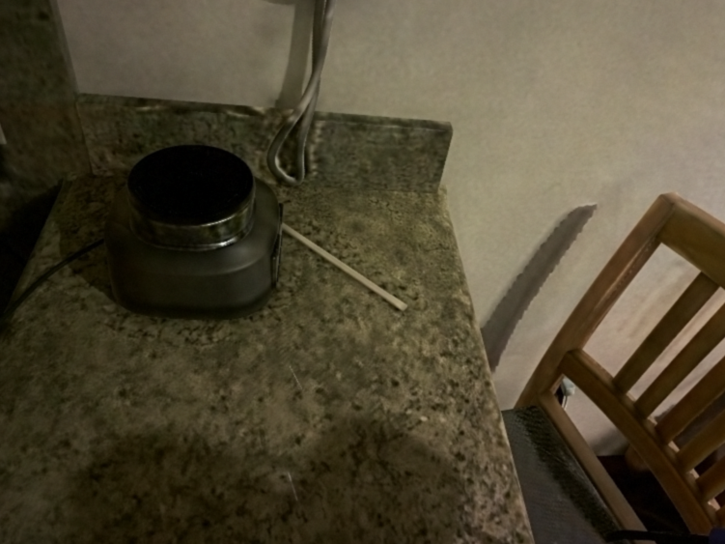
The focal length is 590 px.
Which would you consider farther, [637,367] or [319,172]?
[637,367]

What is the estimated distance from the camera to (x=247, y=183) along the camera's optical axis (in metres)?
0.618

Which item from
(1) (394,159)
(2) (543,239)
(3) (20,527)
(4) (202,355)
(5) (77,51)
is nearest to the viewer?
(3) (20,527)

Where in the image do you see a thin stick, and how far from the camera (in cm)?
(374, 288), 69.0 cm

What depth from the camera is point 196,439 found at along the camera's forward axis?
1.782ft

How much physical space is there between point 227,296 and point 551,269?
0.606 meters

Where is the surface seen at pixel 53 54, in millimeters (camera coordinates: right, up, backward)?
(-338, 239, -667)

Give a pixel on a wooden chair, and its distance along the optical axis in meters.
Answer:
(571,497), 0.886 meters

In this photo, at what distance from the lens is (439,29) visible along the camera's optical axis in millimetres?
689

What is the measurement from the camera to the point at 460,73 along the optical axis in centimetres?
73.1

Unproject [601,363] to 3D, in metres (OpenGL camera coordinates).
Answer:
(0.509, -0.195, -1.230)

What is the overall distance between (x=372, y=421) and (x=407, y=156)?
1.219 ft

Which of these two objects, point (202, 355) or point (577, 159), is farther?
point (577, 159)

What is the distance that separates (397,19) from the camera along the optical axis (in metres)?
0.678

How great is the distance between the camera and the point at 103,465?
1.701ft

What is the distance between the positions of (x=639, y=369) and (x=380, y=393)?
1.633 ft

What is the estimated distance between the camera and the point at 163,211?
0.574 metres

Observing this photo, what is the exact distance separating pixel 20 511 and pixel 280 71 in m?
0.518

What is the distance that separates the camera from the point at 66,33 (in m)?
0.670
